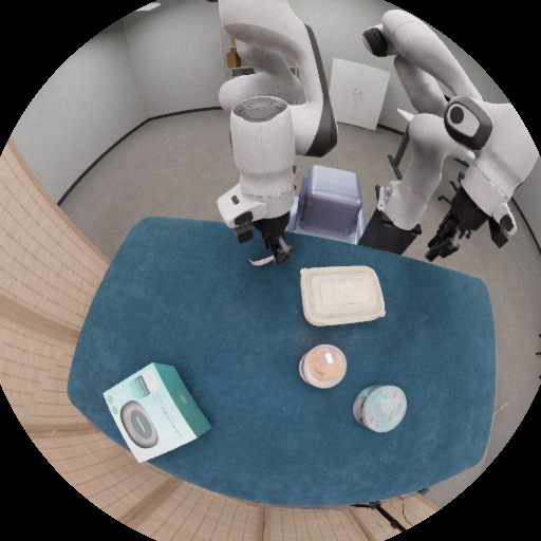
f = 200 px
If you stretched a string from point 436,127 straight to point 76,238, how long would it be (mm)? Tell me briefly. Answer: Looks like 1395 millimetres.
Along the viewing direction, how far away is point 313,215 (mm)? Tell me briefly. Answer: 703 millimetres.
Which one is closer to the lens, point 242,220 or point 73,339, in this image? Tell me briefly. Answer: Point 242,220 is the nearer one.
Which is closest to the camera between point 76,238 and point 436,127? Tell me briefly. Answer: Pretty sure it's point 436,127.
